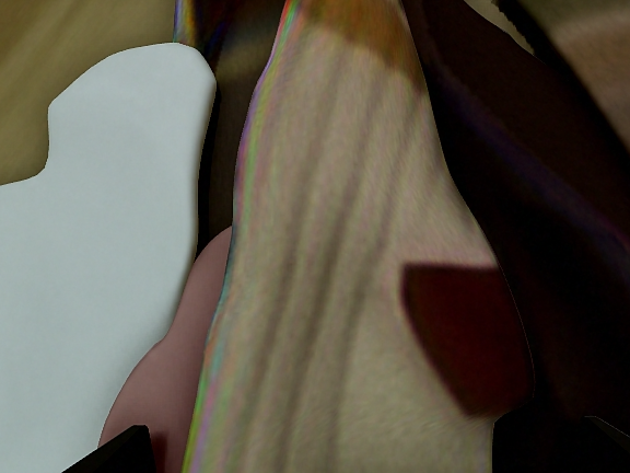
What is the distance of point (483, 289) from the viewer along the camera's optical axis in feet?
0.380

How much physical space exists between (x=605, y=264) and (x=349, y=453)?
74 mm

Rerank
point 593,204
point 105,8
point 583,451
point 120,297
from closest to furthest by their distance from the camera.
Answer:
1. point 583,451
2. point 593,204
3. point 120,297
4. point 105,8

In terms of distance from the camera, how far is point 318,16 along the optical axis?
11.1 centimetres

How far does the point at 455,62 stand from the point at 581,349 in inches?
3.04

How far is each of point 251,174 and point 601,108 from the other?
0.281 ft

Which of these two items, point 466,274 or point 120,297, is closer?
point 466,274

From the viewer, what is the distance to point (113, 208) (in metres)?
0.146

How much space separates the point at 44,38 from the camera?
0.569 ft

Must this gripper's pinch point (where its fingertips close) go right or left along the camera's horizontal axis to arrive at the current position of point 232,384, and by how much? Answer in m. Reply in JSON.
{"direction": "left", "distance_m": 0.027}

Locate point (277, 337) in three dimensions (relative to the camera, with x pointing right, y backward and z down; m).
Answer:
(-0.008, -0.110, 0.021)

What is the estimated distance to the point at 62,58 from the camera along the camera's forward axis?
0.171 m

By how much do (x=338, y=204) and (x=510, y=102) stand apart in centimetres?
5.5

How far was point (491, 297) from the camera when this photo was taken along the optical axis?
0.381 feet

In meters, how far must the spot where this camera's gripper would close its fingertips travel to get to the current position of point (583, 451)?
0.045

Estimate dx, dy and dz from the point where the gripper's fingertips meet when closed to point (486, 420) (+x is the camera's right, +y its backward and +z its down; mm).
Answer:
(29, -6, -2)

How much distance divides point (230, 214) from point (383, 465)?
76 mm

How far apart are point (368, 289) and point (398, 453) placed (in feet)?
0.123

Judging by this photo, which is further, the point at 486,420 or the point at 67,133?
the point at 67,133

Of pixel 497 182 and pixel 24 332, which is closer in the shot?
pixel 497 182

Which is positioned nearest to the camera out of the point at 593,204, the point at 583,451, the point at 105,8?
the point at 583,451

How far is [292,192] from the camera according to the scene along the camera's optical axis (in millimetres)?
108

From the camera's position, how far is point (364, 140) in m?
0.112

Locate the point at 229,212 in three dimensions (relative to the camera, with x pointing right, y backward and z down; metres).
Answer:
(-0.024, -0.146, -0.007)

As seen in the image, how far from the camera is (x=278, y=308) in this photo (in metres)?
0.109

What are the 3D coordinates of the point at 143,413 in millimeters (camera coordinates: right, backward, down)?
(-39, -122, 41)
